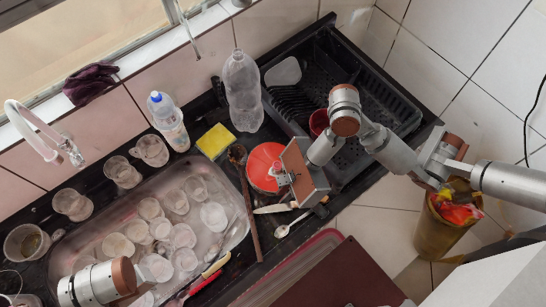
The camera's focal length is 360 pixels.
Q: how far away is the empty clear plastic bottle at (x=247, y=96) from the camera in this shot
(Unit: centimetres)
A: 98.0 centimeters
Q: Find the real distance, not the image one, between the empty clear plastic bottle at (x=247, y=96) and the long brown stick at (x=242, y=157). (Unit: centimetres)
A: 24.6 centimeters
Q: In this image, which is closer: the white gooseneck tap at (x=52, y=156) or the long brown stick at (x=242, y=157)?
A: The white gooseneck tap
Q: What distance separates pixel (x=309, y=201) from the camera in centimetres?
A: 83.5 centimeters
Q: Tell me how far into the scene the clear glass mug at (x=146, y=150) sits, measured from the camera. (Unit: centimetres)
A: 113.9 centimeters
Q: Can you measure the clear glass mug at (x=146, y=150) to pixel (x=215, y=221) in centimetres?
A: 30.8 centimeters
